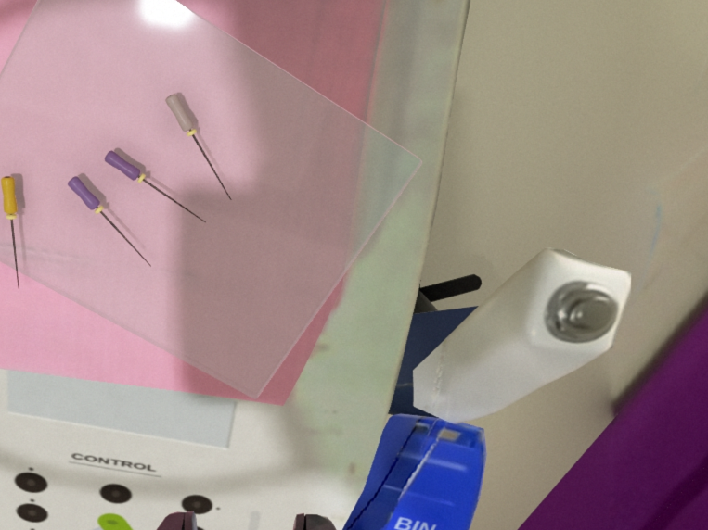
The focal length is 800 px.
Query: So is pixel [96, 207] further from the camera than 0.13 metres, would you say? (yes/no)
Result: Yes
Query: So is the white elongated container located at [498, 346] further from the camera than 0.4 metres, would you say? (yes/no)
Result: No
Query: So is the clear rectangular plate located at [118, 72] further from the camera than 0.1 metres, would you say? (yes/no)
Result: Yes
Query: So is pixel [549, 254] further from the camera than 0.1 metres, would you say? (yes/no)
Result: Yes
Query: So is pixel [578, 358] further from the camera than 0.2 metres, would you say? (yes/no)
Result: Yes
